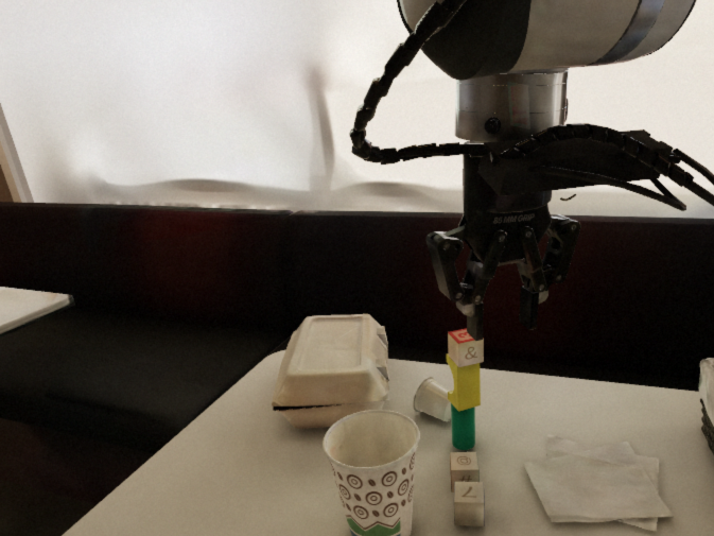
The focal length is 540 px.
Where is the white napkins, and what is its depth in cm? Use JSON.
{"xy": [612, 473], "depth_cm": 59.2}
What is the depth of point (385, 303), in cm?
144.3
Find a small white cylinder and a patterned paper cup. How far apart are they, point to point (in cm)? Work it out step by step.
Small white cylinder: at (436, 397), depth: about 69.3 cm
Patterned paper cup: at (359, 471), depth: about 46.3 cm
Difference across the image: about 8.2 cm
Depth difference = 69.3 - 46.3 = 23.0 cm
Distance = sqrt(difference across the image^2 + depth difference^2) = sqrt(8.2^2 + 23.0^2) = 24.4 cm
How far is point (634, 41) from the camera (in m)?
0.320
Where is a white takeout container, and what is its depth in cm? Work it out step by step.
Location: (337, 383)
Edge pixels: (279, 372), (388, 369)
Apparent span = sqrt((388 - 279)^2 + (372 - 369)^2) = 109 px
Physical span: about 14.7 cm
Depth = focal length * physical span / apparent span = 540 * 14.7 / 109 = 72.8 cm
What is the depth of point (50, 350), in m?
1.603
